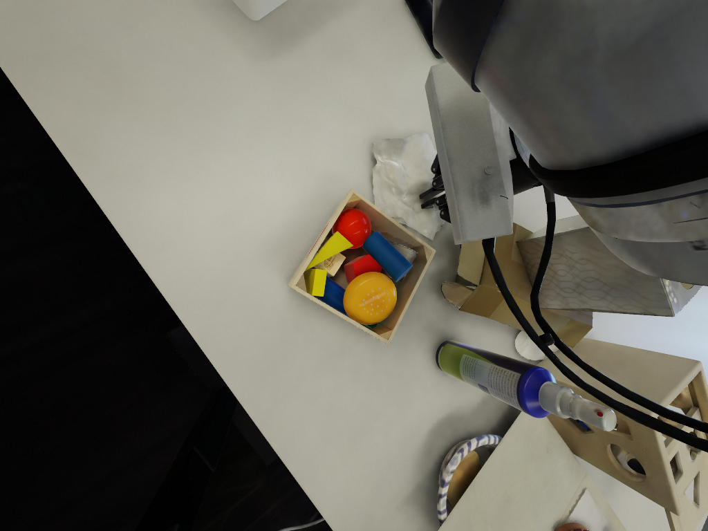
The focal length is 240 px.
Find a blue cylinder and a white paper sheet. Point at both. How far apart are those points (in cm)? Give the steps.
Blue cylinder: pixel (381, 252), depth ≈ 28.4 cm
White paper sheet: pixel (588, 512), depth ≈ 38.4 cm
Difference across the image ≈ 53.8 cm
Depth difference = 38.4 - 28.4 = 10.0 cm
Straight-line distance = sqrt(difference across the image^2 + depth difference^2) = sqrt(53.8^2 + 10.0^2) = 54.7 cm
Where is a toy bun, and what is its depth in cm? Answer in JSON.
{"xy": [375, 292], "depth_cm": 27.2}
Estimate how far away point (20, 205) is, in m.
0.783
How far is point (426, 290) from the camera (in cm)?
36.6
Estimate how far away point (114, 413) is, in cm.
82.4
